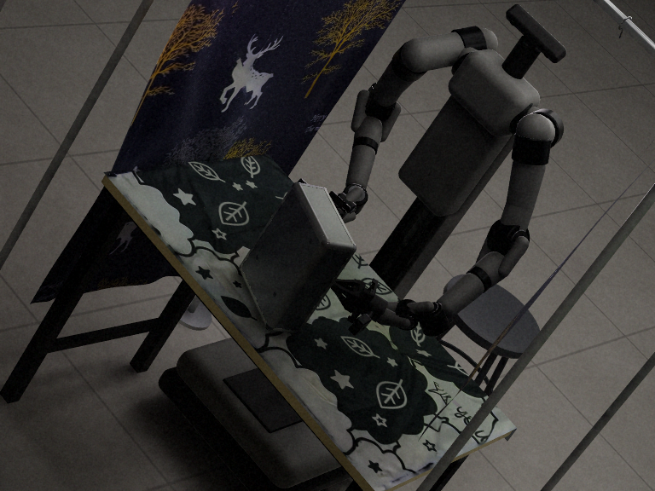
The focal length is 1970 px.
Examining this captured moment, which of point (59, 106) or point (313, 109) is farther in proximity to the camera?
point (59, 106)

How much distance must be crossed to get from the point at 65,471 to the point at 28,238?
910mm

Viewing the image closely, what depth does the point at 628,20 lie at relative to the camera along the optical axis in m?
3.754

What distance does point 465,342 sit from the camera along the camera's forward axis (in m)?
6.432

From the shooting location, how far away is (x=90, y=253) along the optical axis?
4.804 meters

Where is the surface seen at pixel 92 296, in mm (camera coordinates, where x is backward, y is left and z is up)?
(-5588, 665, -144)

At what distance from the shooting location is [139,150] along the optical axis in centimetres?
471.0

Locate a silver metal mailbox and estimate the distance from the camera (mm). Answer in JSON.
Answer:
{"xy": [310, 266], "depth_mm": 4431}

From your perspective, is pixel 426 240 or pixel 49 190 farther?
pixel 49 190

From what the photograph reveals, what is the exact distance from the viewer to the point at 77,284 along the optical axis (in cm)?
484.6

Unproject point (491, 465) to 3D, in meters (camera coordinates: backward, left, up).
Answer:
(-5.975, -0.497, -0.664)

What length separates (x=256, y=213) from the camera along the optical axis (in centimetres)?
490.0

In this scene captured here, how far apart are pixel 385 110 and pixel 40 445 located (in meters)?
1.218

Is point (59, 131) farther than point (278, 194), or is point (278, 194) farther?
point (59, 131)

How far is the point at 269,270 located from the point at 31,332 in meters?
1.033

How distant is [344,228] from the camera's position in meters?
4.479

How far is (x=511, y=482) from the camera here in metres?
5.956

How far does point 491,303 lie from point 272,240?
4.383 ft
